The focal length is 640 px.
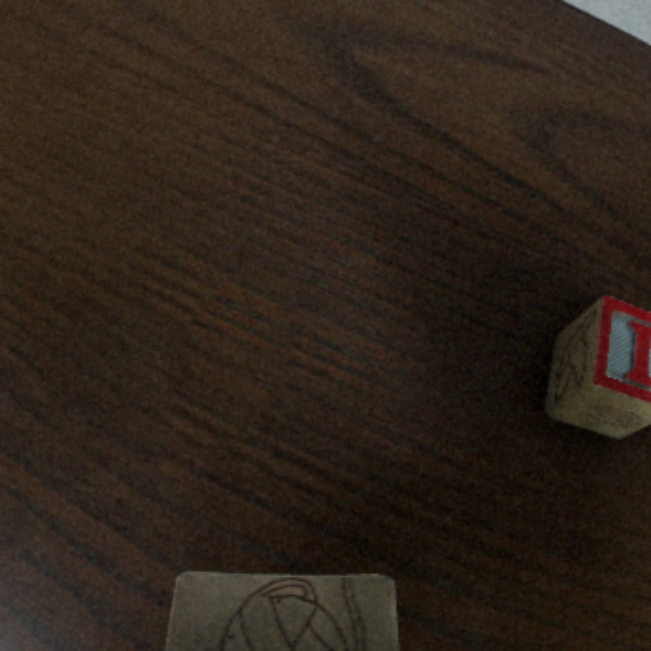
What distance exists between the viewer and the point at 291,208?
20.3cm

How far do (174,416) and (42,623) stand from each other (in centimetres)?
6.8

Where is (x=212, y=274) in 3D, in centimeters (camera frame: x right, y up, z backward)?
(-3.4, 1.5, -18.9)

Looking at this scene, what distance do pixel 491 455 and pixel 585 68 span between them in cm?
18.9

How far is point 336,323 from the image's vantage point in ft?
0.620

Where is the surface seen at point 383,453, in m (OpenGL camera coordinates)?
(0.016, -0.036, -0.175)

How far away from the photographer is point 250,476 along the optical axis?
167 millimetres

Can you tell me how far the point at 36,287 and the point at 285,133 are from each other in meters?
0.099

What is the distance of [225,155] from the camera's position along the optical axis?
207 millimetres

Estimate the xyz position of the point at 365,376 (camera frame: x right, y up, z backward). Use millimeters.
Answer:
(11, -15, -184)

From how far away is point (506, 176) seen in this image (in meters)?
0.223

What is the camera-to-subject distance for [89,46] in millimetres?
218

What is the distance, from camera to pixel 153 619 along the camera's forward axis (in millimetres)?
148

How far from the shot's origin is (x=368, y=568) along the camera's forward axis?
16.2 centimetres

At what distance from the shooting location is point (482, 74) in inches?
9.63

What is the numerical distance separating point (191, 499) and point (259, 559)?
0.024 metres

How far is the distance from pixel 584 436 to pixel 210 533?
0.376 feet

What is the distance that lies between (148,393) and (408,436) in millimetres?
73
